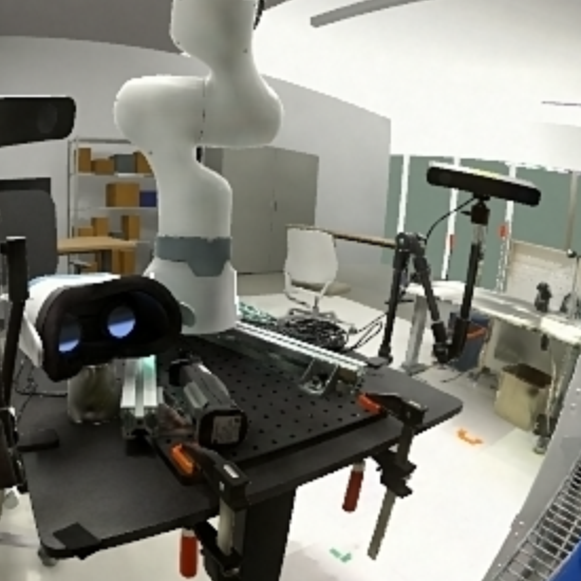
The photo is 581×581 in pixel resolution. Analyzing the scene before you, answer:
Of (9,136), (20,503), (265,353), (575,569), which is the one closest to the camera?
(9,136)

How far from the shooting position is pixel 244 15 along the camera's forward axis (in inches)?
18.03

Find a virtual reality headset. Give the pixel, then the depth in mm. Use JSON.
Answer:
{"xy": [64, 343], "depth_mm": 401}

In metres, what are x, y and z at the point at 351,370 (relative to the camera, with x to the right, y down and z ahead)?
(0.085, 0.107, 0.558)

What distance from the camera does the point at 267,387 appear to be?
0.564 metres

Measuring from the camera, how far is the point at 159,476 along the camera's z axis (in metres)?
0.360

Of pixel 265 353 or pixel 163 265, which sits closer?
pixel 163 265

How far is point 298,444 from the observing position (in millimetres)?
435

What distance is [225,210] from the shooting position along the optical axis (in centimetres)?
60.0

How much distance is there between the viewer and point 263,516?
19.25 inches

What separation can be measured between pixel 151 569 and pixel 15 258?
3.576ft

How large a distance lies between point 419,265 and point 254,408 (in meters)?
0.366

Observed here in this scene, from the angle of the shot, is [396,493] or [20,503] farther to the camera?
[20,503]

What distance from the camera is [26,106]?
182 millimetres

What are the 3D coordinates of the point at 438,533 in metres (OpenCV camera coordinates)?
(0.574, 0.845, 1.279)

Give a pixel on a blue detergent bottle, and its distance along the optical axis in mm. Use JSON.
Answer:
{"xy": [573, 579], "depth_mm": 224}

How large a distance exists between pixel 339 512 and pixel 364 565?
26.8cm

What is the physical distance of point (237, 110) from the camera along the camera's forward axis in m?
0.552

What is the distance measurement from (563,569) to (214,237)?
576 millimetres
